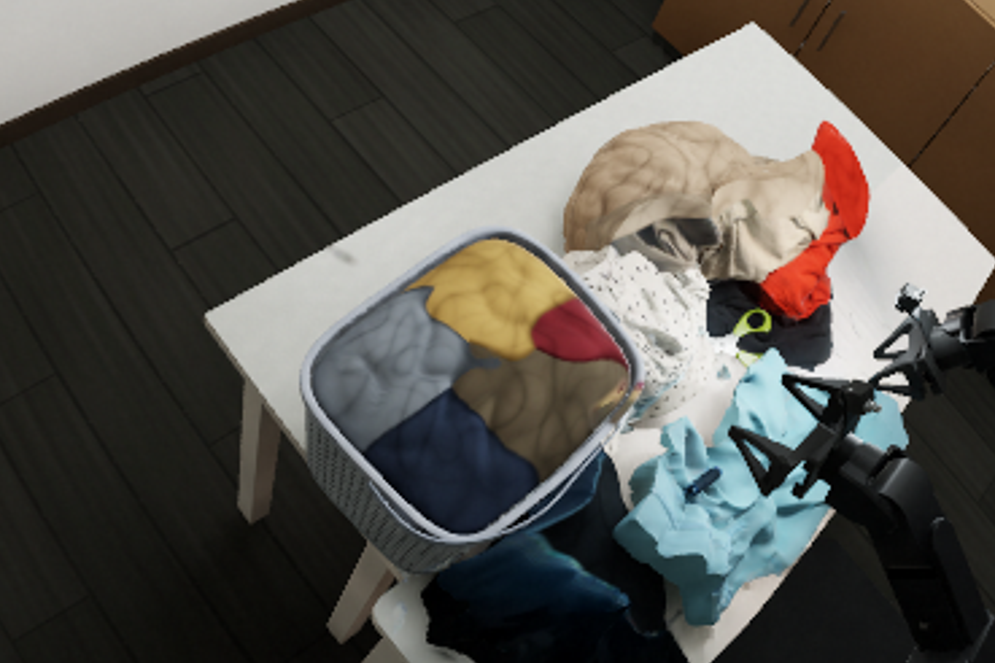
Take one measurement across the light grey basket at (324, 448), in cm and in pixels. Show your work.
Actual span ≈ 37.6 cm
Edge pixels: (340, 510), (583, 283)
Span in the image = √((583 − 340)² + (510 − 283)²) = 333 px
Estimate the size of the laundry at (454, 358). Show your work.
Actual span ≈ 24.5 cm
Edge pixels: (398, 293), (552, 473)
Span in the image = √((552 − 398)² + (473 − 293)²) = 237 px
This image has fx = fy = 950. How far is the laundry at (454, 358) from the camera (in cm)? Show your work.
Depth = focal length × actual span / span in the image = 950 × 24.5 / 237 = 98.2 cm
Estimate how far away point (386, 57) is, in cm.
255.0
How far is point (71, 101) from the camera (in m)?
2.209
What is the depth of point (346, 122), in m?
2.395
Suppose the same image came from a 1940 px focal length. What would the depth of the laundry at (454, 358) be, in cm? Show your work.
Depth = focal length × actual span / span in the image = 1940 × 24.5 / 237 = 200.5 cm
